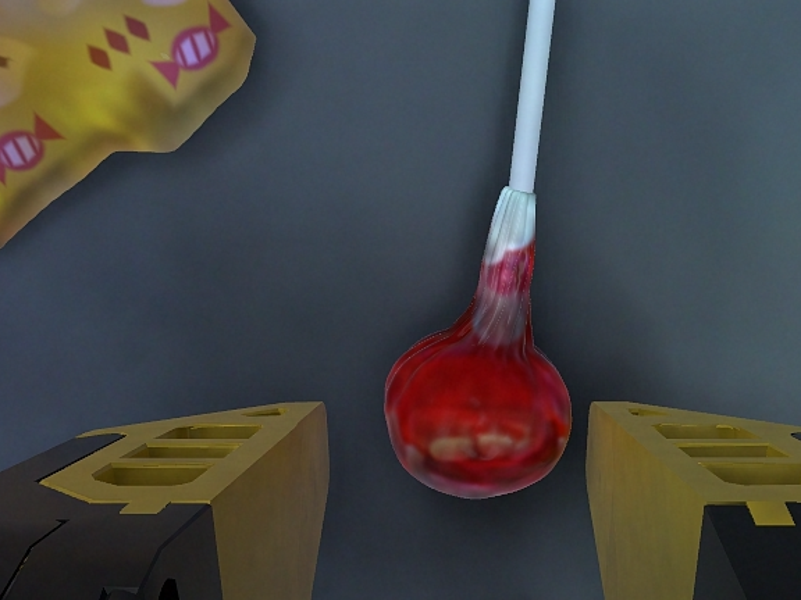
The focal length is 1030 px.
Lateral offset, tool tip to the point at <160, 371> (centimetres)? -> left: 4.9
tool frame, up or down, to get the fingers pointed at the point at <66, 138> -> up
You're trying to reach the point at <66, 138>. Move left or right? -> left
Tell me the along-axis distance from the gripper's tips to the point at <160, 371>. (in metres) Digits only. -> 0.016
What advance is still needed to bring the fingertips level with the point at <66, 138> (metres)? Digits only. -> 0.012
